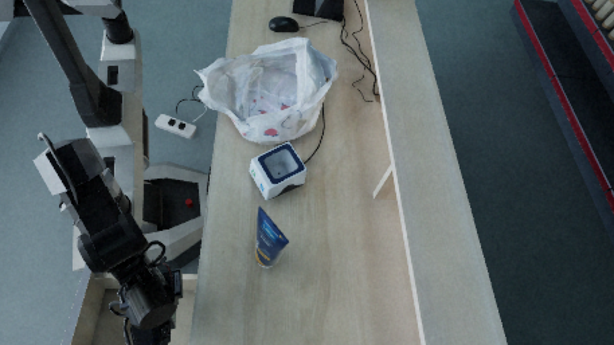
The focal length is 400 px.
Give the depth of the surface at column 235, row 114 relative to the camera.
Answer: 106.1 centimetres
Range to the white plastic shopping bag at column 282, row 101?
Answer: 114.3 centimetres
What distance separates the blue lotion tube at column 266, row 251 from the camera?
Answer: 80.5 centimetres
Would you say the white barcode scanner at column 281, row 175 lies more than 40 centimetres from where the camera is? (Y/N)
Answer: Y
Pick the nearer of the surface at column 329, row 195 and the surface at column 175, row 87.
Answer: the surface at column 329, row 195
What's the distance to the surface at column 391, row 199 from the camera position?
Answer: 102.6 centimetres
